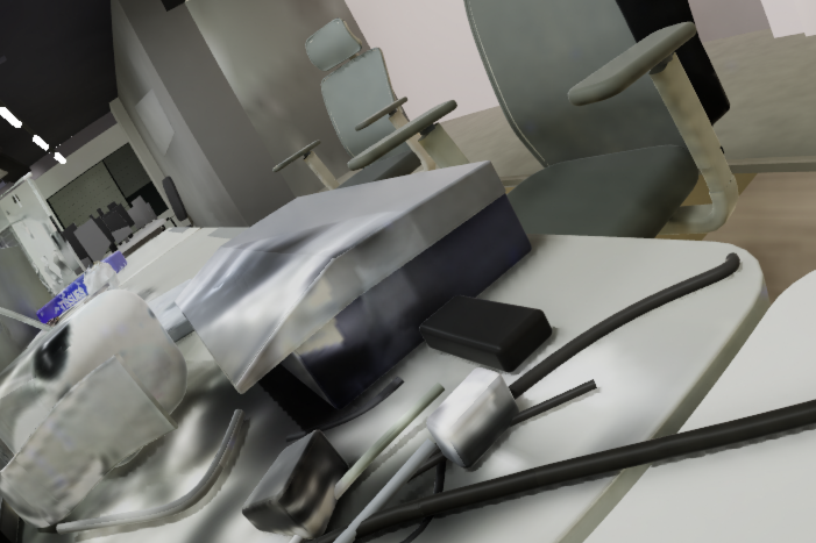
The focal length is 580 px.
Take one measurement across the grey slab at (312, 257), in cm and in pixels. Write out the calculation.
Physical span: about 14.9 cm
Edge pixels: (202, 342), (426, 171)
Span in the image = sqrt((426 - 202)^2 + (342 - 171)^2) = 282 px
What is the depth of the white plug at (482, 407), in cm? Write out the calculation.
Physical span: about 2.8 cm
Edge pixels: (441, 449), (506, 384)
Span in the image = sqrt((506 - 441)^2 + (449 - 384)^2) = 92 px
Depth = focal length * physical span / span in the image = 580 * 2.8 / 92 = 17.7 cm
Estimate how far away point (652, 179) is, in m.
1.023
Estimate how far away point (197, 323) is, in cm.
32.9
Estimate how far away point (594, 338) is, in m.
0.194
